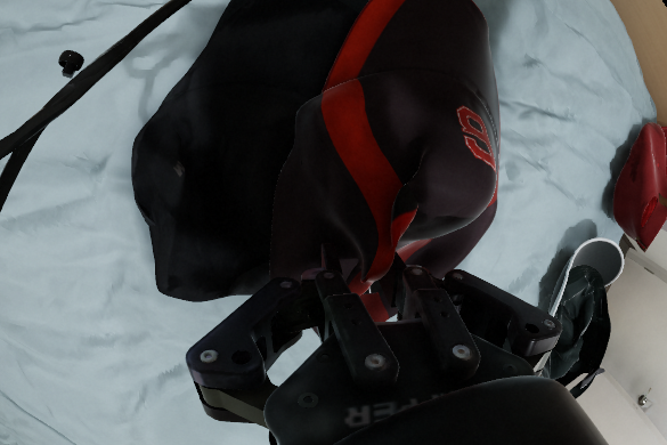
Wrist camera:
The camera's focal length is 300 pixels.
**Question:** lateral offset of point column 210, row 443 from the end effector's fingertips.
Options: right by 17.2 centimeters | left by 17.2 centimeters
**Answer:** left by 17.2 centimeters

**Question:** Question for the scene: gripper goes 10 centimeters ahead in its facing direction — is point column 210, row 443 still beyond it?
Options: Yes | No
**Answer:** No

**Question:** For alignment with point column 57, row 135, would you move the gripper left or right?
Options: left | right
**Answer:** left

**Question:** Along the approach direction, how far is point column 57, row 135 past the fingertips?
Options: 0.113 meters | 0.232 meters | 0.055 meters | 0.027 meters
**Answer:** 0.055 meters

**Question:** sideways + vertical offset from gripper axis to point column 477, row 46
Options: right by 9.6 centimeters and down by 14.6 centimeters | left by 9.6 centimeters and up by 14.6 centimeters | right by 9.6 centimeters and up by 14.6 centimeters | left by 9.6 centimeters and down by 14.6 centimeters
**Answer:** right by 9.6 centimeters and up by 14.6 centimeters

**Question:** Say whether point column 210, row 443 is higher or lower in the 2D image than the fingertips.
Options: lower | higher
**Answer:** lower

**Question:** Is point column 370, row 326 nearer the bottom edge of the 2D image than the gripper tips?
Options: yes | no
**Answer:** yes

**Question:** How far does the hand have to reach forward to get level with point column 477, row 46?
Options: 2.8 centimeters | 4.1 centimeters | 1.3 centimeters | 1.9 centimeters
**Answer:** 4.1 centimeters

